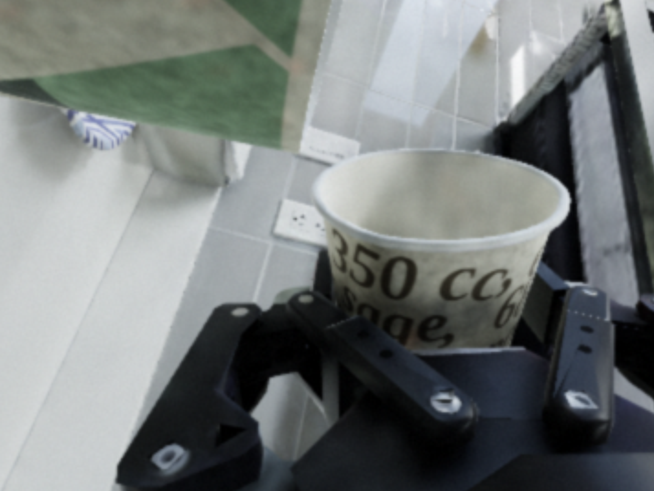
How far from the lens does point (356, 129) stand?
78.7 centimetres

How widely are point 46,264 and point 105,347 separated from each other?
15.3cm

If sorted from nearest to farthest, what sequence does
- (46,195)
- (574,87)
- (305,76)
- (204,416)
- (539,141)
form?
1. (305,76)
2. (204,416)
3. (46,195)
4. (574,87)
5. (539,141)

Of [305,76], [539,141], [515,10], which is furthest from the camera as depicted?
[515,10]

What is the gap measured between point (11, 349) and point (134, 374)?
0.147 metres

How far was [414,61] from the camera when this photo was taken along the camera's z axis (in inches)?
35.37

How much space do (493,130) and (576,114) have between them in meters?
0.287

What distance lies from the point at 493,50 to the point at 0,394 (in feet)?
3.688

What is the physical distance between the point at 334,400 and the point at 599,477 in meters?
0.072

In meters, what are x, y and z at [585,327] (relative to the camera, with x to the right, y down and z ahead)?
(0.064, 0.020, 0.092)

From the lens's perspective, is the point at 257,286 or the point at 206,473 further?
the point at 257,286

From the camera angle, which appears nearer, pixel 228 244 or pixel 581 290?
pixel 581 290

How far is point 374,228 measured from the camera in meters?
0.179

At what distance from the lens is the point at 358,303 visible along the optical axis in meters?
0.125

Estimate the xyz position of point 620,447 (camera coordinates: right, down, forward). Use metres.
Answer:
(0.054, 0.037, 0.068)

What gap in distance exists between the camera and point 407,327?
11.7cm

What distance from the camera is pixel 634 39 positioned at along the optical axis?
513mm

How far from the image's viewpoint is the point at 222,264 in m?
0.631

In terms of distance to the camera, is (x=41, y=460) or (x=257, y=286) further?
(x=257, y=286)

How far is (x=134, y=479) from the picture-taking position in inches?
2.69

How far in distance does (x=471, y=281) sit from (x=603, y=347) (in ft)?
0.111

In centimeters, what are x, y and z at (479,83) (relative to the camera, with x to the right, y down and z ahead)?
(36.3, -38.3, 91.4)

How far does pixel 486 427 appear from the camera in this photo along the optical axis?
74mm
